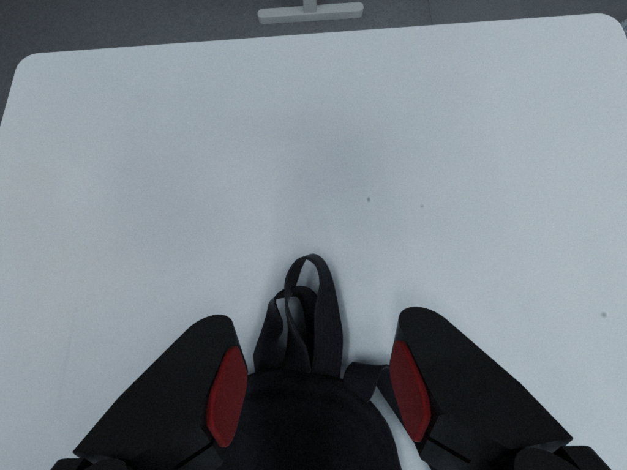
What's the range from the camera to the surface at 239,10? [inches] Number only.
49
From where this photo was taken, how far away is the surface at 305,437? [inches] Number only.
5
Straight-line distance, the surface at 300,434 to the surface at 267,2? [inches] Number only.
80
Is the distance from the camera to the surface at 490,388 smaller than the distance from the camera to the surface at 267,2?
yep
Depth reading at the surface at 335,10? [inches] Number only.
46
